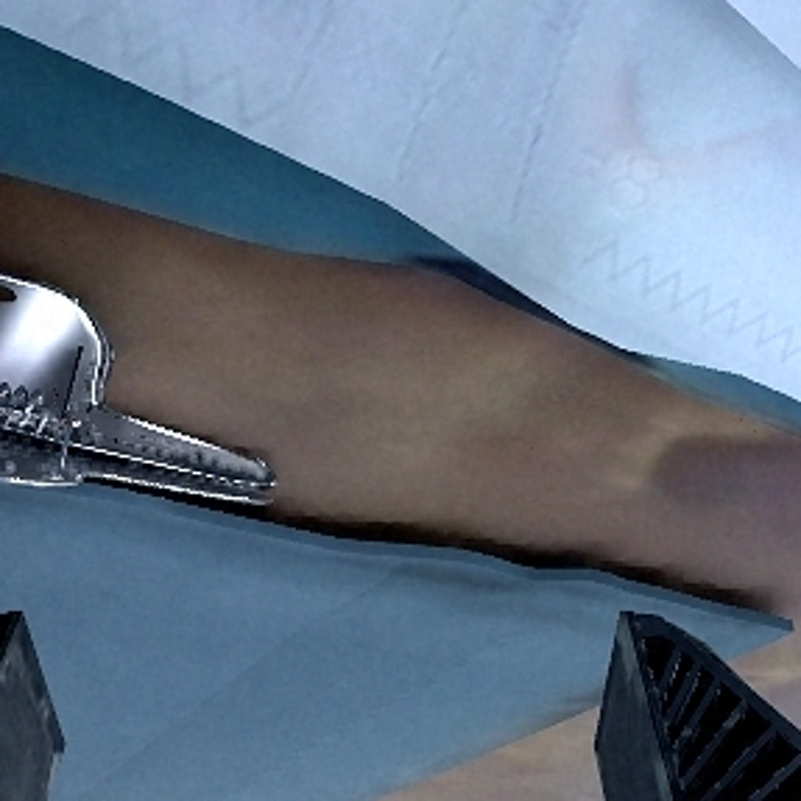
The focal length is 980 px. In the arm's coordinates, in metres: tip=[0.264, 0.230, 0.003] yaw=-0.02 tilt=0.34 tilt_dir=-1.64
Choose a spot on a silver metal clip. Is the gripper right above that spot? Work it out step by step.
Silver metal clip: pixel (18, 364)
Spot straight below the gripper: (355, 222)
Gap right in the image ≈ -0.078 m
Gap up in the image ≈ -0.050 m
Image right, in the arm's axes = (cos(yaw), sin(yaw)) = (cos(-0.02), sin(-0.02)) = (1.000, -0.020)
Image up, in the arm's axes = (-sin(yaw), cos(yaw)) = (0.020, 1.000)
Move = gap right × image right + gap up × image up = -0.078 × (1.000, -0.020) + (-0.050) × (0.020, 1.000) = (-0.079, -0.048) m
Goal = tip + move = (0.264, 0.230) + (-0.079, -0.048) = (0.185, 0.182) m
Length of the move = √((-0.079)² + (-0.048)²) = 0.092 m
Lined up (within 0.02 m)? 0.092 ≥ 0.02, so no
